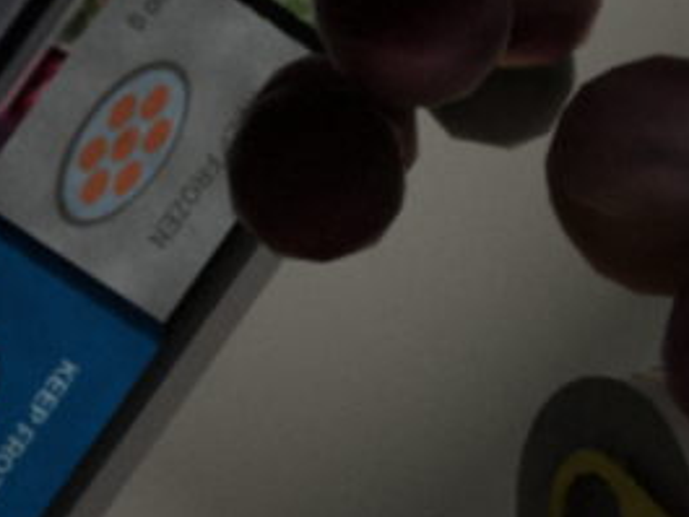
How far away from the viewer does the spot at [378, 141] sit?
20.0 cm
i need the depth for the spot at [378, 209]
20.0 cm
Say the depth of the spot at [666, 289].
19.2 cm
